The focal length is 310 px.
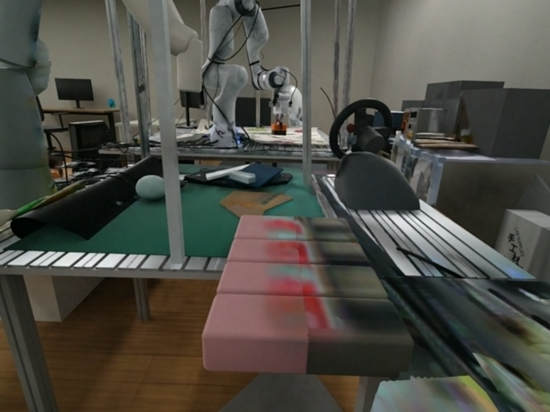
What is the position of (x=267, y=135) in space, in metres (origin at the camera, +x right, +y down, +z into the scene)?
(-0.050, -0.480, 2.126)

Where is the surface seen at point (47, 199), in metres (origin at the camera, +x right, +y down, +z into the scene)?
(-0.533, -0.016, 0.727)

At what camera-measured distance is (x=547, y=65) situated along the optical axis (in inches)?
72.47

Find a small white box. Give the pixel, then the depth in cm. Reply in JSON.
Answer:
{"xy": [242, 178], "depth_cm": 103.3}

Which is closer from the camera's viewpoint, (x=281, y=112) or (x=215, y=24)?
(x=215, y=24)

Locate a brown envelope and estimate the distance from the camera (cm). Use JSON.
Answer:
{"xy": [249, 200], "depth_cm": 93.7}

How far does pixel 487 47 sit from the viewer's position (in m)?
2.378

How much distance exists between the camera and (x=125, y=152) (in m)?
1.393

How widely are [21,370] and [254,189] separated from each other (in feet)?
2.529

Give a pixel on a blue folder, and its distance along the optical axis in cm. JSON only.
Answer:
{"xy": [263, 175], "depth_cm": 111.4}

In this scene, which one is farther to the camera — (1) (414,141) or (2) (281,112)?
(1) (414,141)

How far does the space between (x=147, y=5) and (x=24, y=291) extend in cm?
68.2

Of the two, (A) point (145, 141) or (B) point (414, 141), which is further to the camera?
(B) point (414, 141)

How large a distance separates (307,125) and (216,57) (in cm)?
67.8

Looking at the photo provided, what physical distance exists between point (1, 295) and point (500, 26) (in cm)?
310.9

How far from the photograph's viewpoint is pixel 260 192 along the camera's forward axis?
40.48 inches

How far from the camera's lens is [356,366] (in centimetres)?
34.4

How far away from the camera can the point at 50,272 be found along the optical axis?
56.5 centimetres

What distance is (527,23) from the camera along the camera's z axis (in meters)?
2.000

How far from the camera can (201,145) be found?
1490mm
